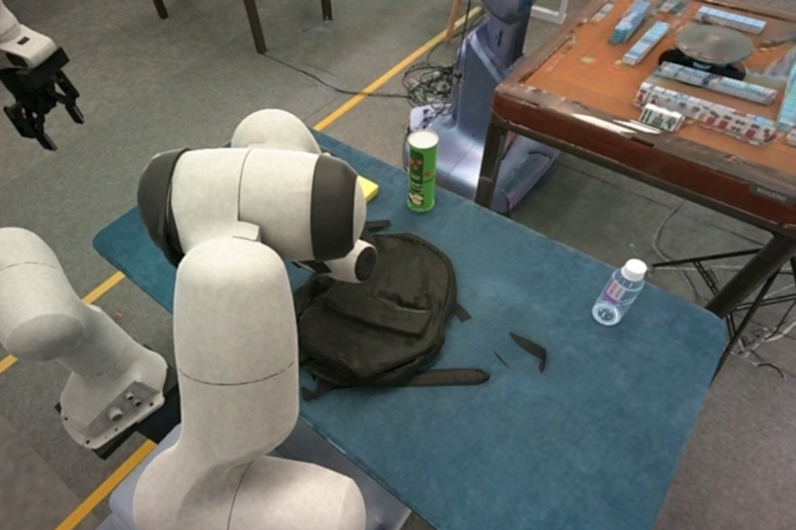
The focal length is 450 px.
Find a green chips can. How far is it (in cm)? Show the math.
Pixel: (424, 155)
Edge pixels: (423, 129), (423, 209)
Apparent span = 209 - 129 = 80 px
True span ≈ 20.3 cm
Distance = focal length × true span / apparent span = 450 × 20.3 / 80 = 114.2 cm
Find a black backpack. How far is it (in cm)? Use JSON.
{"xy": [384, 322], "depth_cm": 96.4}
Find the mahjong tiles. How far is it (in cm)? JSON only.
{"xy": [651, 96], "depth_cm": 137.4}
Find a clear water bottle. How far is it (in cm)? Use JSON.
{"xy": [619, 296], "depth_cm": 89.9}
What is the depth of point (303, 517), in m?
0.445
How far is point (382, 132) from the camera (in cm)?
263.4
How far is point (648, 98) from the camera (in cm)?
138.4
